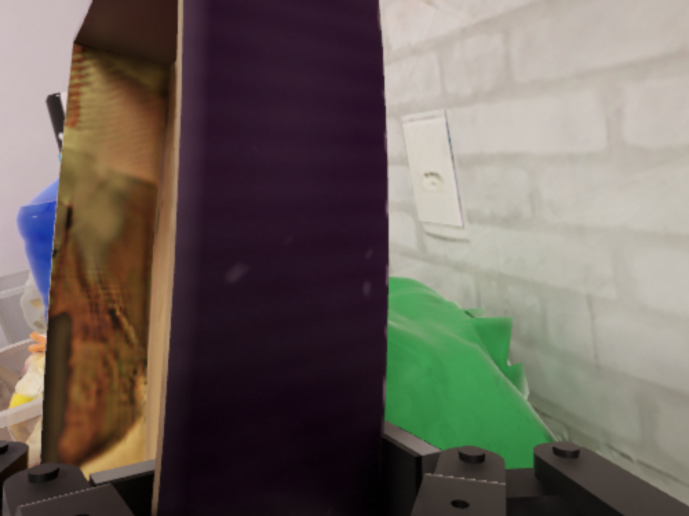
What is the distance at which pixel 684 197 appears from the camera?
34.8 cm

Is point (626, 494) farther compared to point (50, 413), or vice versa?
point (50, 413)

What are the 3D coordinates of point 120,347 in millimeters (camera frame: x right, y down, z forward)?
(-117, 46, 286)

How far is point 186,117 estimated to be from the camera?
9.1 centimetres

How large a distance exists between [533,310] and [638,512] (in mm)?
435

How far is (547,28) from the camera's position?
0.395 meters

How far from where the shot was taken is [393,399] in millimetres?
404

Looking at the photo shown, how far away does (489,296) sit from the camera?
0.554 metres

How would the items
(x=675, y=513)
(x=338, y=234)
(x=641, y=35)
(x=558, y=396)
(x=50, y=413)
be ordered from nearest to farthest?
(x=675, y=513) < (x=338, y=234) < (x=50, y=413) < (x=641, y=35) < (x=558, y=396)

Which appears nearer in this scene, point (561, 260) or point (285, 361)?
point (285, 361)

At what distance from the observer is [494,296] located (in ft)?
1.797

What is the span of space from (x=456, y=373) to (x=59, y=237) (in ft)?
0.968

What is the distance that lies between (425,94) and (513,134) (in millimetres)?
124

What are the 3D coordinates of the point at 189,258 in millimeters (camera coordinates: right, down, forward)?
(-26, 0, 91)

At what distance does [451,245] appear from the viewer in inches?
23.04

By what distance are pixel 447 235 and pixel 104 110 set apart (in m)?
0.395

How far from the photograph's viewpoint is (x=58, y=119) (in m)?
1.051

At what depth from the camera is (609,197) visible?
0.396 metres

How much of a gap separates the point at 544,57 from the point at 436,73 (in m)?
0.135

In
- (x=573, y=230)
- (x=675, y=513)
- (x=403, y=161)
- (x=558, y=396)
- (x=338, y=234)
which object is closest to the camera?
(x=675, y=513)

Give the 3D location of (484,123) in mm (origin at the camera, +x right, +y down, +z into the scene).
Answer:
(127, -123, 484)

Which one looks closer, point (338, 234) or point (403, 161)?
point (338, 234)

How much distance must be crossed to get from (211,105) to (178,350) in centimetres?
4.3
